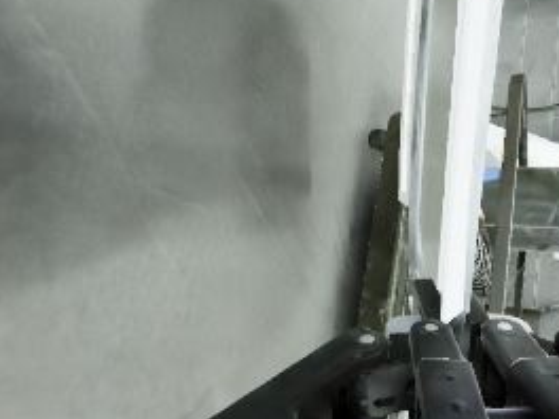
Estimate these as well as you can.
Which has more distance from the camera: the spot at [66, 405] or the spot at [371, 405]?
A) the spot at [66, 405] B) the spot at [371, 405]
A
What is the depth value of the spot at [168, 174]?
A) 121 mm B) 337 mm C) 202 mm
C
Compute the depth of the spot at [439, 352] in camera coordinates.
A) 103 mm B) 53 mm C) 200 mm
A
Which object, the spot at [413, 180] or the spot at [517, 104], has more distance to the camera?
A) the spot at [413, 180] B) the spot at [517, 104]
B
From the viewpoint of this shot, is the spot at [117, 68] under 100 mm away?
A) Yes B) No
B
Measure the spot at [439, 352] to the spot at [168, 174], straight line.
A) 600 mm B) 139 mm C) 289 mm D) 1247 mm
B
